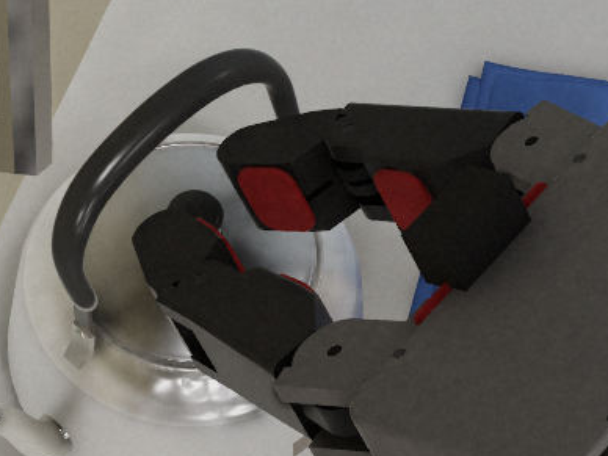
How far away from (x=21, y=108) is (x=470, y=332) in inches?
22.03

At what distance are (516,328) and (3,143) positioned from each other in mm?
542

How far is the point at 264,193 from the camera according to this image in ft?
3.88

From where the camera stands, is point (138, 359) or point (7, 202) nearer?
point (7, 202)

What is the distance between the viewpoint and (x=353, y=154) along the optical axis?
3.780 ft

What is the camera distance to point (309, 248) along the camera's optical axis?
123.9 centimetres

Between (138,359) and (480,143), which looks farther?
(138,359)

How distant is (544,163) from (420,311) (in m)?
0.09

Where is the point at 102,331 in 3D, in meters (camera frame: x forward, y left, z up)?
(1.217, 0.086, -0.044)

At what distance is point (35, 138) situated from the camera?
47.8cm

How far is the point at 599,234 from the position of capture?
102.8cm

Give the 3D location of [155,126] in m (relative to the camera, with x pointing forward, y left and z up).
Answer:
(1.181, 0.062, 0.042)

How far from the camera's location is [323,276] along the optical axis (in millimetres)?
1240

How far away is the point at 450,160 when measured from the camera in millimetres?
1111

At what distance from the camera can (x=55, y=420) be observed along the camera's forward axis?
125.7 cm

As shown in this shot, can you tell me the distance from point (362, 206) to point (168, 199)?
0.10 meters

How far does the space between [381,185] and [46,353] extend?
0.18 m

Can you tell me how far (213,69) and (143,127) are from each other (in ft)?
0.14

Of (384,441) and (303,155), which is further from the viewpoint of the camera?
(303,155)

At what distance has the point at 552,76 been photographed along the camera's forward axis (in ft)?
4.58

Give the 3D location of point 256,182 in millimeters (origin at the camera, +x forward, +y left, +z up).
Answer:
(1179, 20, 19)

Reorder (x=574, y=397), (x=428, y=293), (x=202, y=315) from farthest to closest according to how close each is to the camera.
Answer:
(x=428, y=293)
(x=202, y=315)
(x=574, y=397)

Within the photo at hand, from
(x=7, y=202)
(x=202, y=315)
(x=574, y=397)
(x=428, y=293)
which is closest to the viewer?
(x=7, y=202)
